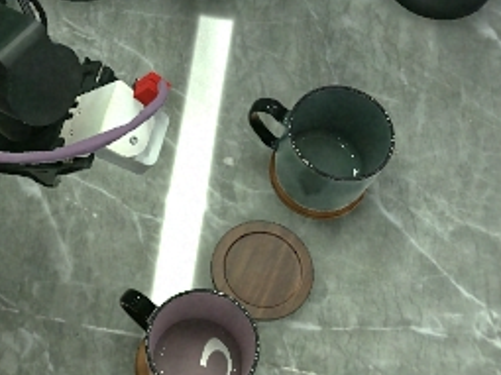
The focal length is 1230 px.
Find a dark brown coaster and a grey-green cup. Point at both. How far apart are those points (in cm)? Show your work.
Dark brown coaster: at (278, 281), depth ≈ 108.5 cm
Grey-green cup: at (317, 138), depth ≈ 112.9 cm
Offset across the image ≈ 13.3 cm
Depth offset = 112.9 − 108.5 = 4.4 cm
Distance = √(offset across the image² + depth offset²) = √(13.3² + 4.4²) = 14.0 cm
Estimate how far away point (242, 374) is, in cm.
102.1
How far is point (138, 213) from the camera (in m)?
1.112
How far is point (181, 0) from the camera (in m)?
1.201
